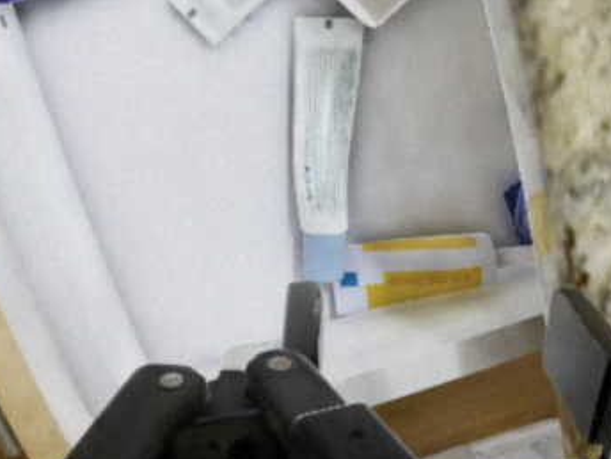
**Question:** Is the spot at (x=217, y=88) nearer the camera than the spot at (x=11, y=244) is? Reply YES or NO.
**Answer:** NO

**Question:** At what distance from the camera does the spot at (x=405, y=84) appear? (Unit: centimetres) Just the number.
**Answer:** 29.7

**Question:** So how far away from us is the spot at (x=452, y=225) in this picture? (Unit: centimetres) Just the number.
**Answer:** 31.7

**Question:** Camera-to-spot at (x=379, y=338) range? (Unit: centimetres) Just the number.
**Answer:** 29.3

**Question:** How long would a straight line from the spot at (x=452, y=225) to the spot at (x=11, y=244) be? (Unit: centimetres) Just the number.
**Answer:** 18.8

